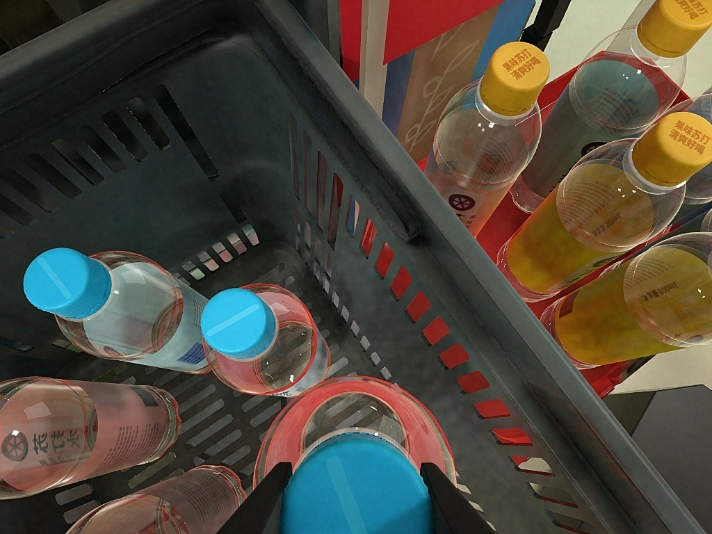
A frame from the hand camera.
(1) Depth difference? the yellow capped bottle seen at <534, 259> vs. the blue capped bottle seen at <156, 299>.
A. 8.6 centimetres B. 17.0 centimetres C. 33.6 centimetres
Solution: A
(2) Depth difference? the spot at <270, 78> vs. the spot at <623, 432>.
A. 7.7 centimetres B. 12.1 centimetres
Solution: A
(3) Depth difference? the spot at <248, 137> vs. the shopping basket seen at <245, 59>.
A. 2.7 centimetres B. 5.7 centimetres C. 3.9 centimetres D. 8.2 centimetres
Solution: B
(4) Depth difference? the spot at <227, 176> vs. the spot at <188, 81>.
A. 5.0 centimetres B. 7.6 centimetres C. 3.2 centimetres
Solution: B
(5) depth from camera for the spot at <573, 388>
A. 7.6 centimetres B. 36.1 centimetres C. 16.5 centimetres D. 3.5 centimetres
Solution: C
